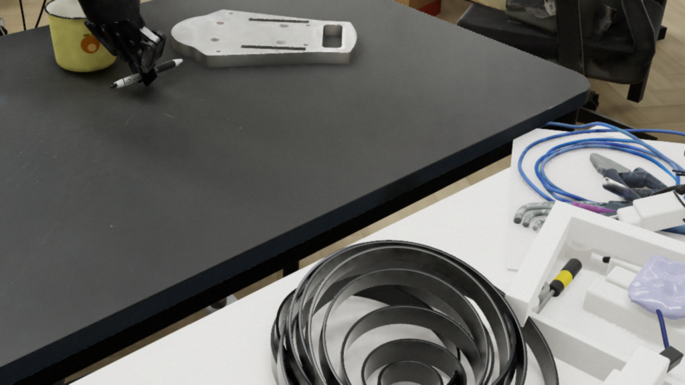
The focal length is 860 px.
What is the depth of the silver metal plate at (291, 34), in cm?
132.0
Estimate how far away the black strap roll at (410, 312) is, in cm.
79.1
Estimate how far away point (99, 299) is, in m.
0.814
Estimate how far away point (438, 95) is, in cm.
122.1
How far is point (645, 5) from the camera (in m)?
2.533
